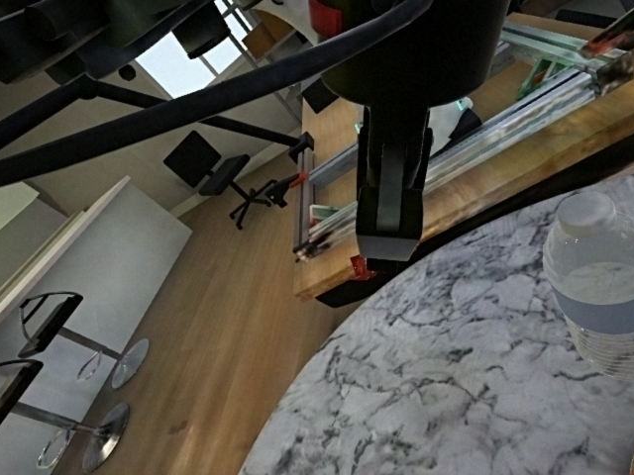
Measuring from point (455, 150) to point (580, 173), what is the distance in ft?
0.577

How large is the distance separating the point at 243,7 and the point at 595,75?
47.1 cm

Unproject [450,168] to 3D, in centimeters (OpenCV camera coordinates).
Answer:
(20.6, -10.6, 50.1)

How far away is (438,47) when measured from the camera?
0.355 feet

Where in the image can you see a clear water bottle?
[602, 278]

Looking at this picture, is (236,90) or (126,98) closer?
(236,90)

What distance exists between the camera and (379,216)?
0.132 m

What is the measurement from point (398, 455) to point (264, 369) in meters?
1.456

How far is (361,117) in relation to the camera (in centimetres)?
50.7

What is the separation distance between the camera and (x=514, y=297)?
0.382 metres

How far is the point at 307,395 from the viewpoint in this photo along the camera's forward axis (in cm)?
48.2

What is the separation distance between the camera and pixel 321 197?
2.404 feet

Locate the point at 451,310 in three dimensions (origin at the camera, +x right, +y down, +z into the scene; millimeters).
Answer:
(175, 94, 423)

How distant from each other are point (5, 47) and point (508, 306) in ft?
1.443

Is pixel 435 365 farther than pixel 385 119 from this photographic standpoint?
Yes

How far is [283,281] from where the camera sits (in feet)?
6.900

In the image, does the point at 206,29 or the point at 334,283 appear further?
the point at 334,283

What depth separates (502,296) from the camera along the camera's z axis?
1.284ft
